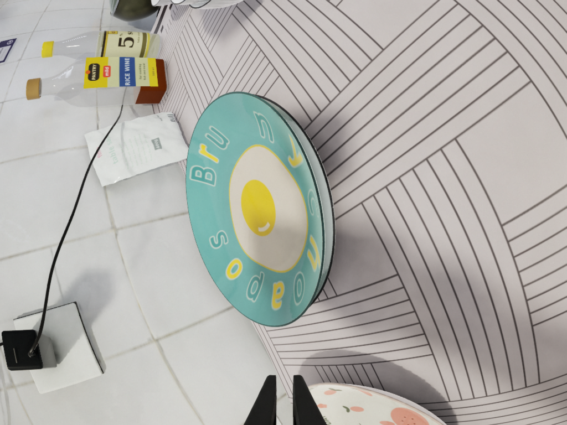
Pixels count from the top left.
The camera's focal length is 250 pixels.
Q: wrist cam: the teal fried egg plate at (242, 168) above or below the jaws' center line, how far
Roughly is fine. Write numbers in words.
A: Up: seven centimetres
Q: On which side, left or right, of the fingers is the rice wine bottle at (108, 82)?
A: Left
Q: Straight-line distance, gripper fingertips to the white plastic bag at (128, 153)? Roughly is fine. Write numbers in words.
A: Thirty-three centimetres
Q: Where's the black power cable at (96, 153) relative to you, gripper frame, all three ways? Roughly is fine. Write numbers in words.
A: Left: twenty-two centimetres / up: ten centimetres / forward: seventeen centimetres
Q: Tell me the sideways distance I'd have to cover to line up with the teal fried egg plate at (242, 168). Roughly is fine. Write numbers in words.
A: Left: four centimetres
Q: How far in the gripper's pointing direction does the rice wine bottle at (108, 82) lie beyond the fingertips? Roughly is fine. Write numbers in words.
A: Twenty-six centimetres
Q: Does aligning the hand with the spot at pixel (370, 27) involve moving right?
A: Yes
